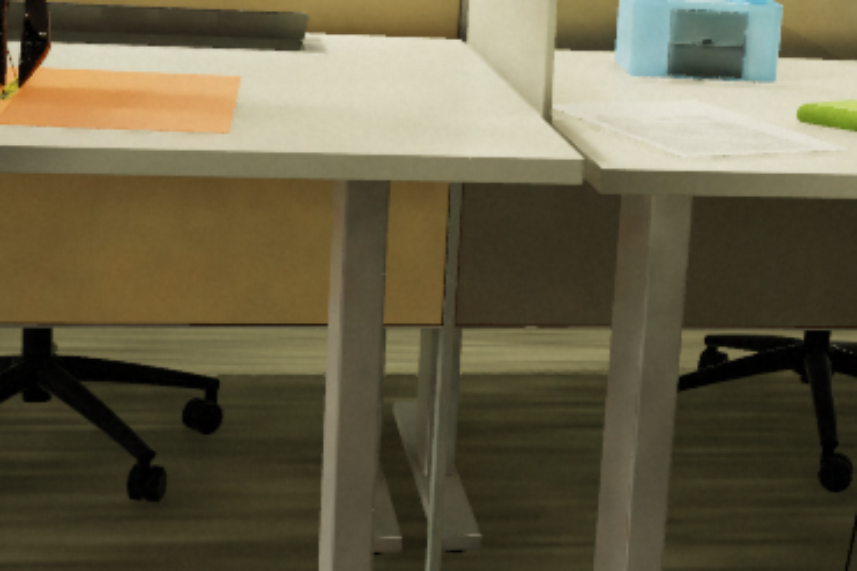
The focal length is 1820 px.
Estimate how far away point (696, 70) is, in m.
2.35
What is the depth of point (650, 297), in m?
2.15
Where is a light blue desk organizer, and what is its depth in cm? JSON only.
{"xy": [664, 19], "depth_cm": 233.3}
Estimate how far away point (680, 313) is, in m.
2.16
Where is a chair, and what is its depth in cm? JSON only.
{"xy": [816, 352], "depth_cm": 348.0}
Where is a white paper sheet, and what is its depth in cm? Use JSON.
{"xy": [661, 121], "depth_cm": 201.8}
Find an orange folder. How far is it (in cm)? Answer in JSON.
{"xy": [100, 95], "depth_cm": 188.3}
